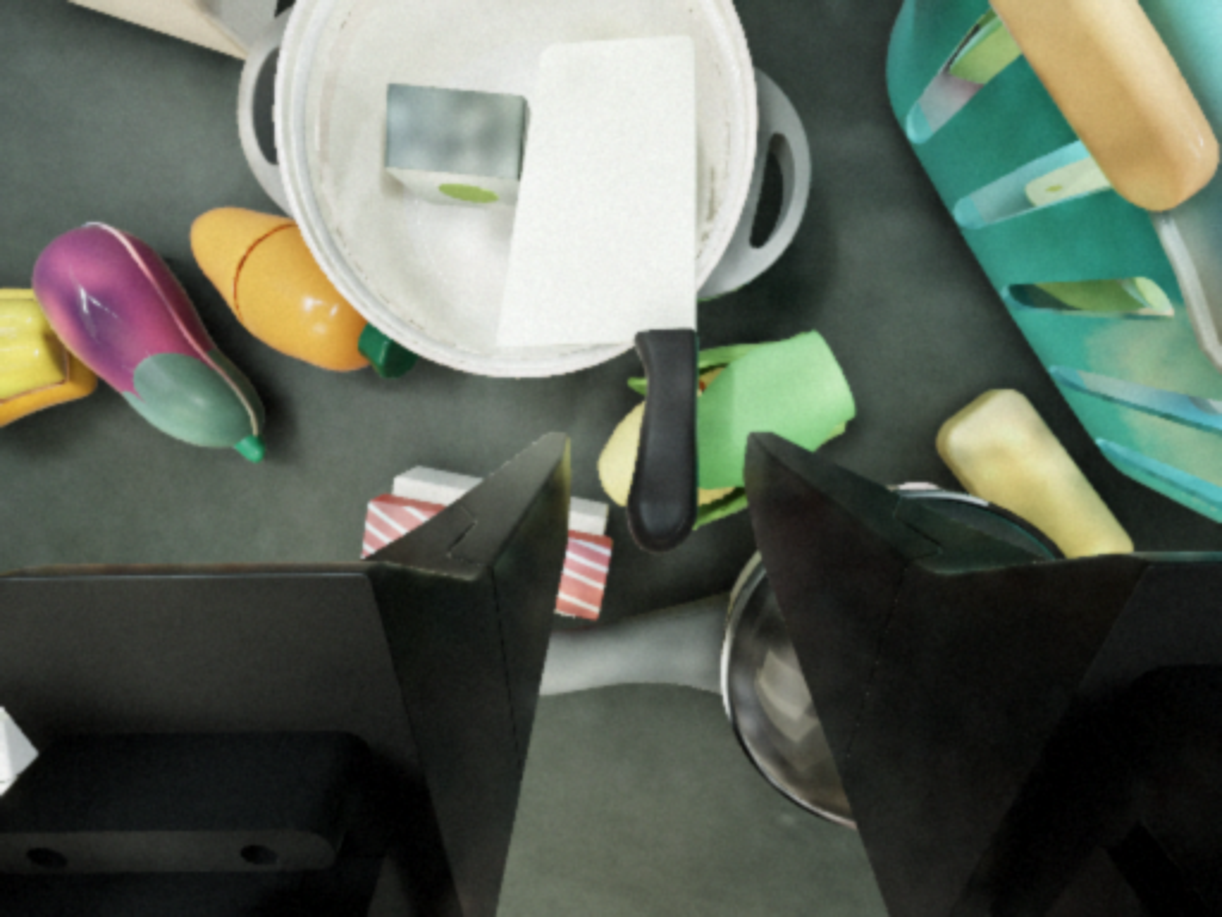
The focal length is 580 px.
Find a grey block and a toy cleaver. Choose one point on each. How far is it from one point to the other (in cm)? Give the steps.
Grey block: at (437, 125), depth ≈ 15.7 cm
Toy cleaver: at (595, 130), depth ≈ 14.8 cm
Gap across the image ≈ 4.3 cm
Depth gap = 15.7 − 14.8 = 0.9 cm
Straight-line distance = √(gap across the image² + depth gap²) = √(4.3² + 0.9²) = 4.4 cm
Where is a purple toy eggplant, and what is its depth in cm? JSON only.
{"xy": [96, 263], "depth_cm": 17.2}
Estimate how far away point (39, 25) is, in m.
0.193
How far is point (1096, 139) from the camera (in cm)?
8.6
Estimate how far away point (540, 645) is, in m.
0.085
